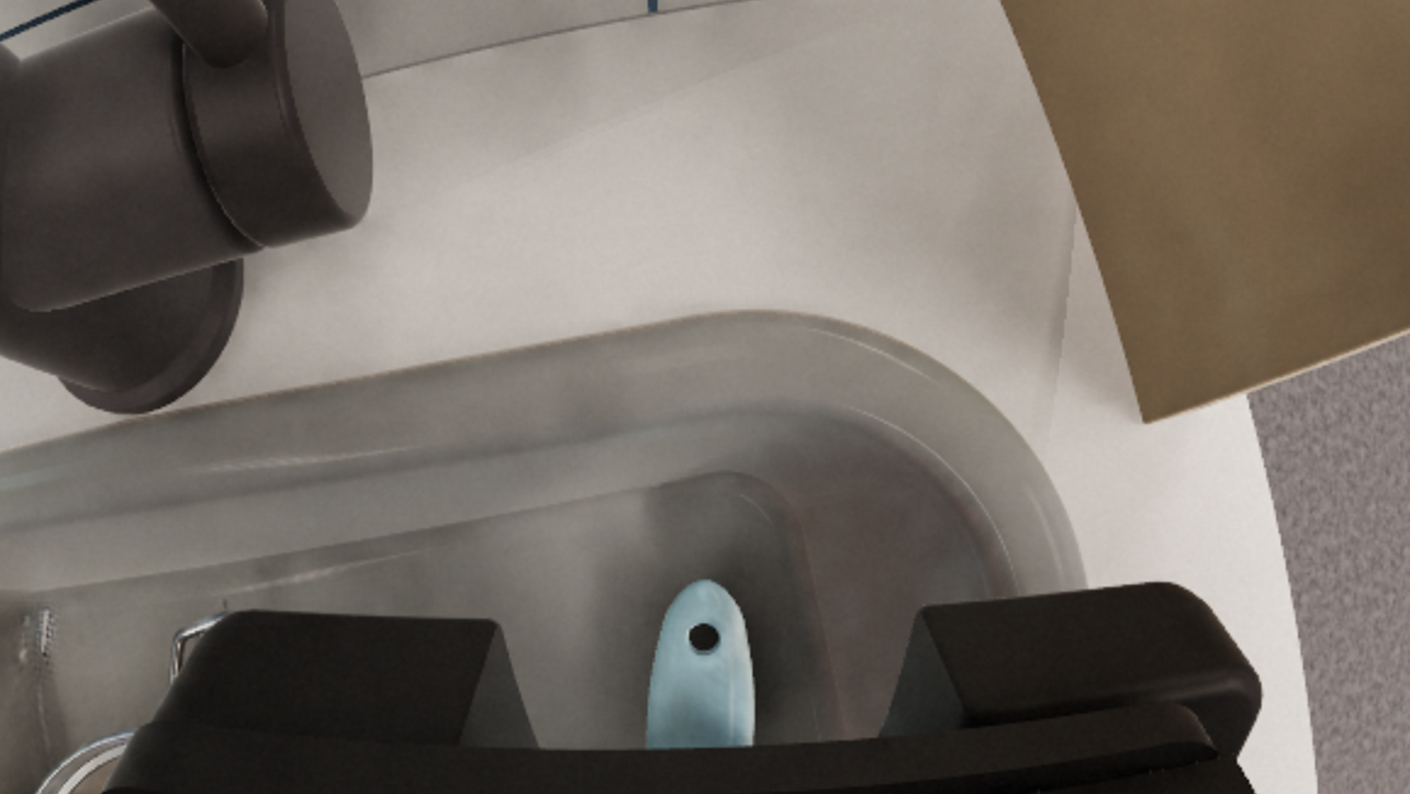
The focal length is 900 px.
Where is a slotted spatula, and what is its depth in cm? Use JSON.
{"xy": [687, 712], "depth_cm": 14.6}
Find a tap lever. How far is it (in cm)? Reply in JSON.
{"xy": [278, 23], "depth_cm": 7.1}
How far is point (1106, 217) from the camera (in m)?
0.12
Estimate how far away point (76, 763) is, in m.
0.13
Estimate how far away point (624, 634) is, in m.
0.17
